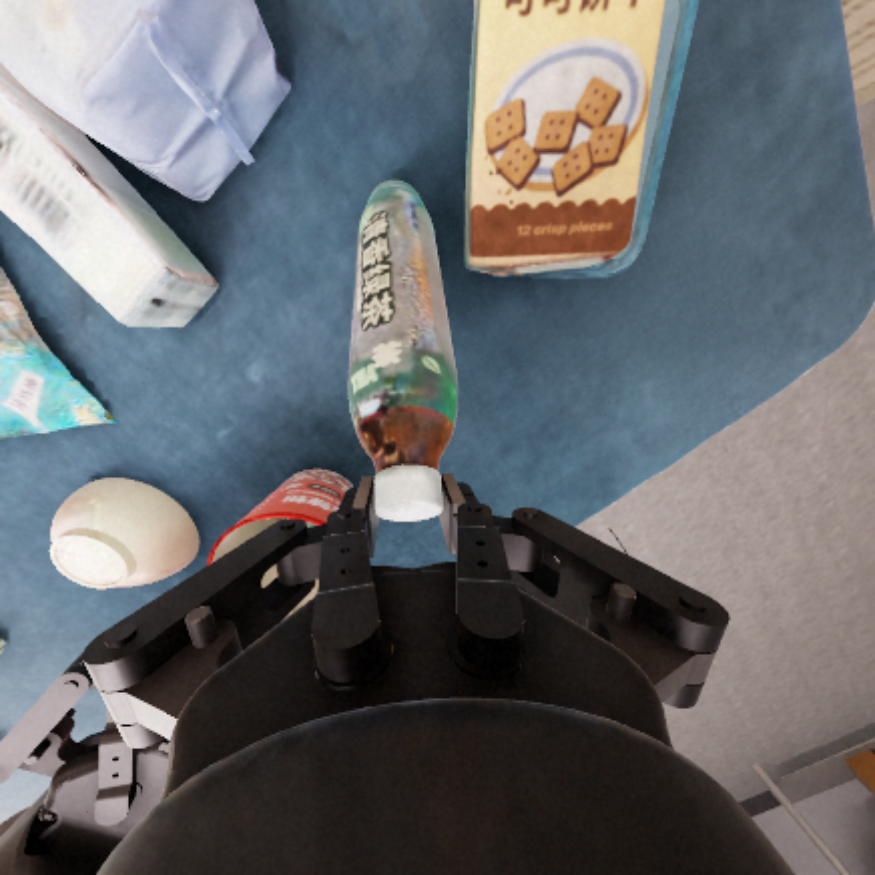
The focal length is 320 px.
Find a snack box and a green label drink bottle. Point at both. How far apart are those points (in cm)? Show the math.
Snack box: at (542, 147), depth ≈ 17.3 cm
Green label drink bottle: at (396, 281), depth ≈ 16.2 cm
Gap across the image ≈ 11.0 cm
Depth gap = 17.3 - 16.2 = 1.1 cm
Distance = √(gap across the image² + depth gap²) = √(11.0² + 1.1²) = 11.1 cm
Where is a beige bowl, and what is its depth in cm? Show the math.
Location: (139, 522)
Edge pixels: (124, 480), (124, 585)
Size in the image = 585 - 480 = 105 px
Physical size ≈ 9.7 cm
Depth = focal length · physical size / size in the image = 320 · 9.7 / 105 = 29.6 cm
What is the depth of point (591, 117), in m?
0.170
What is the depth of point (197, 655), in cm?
7.0
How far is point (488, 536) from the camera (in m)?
0.089
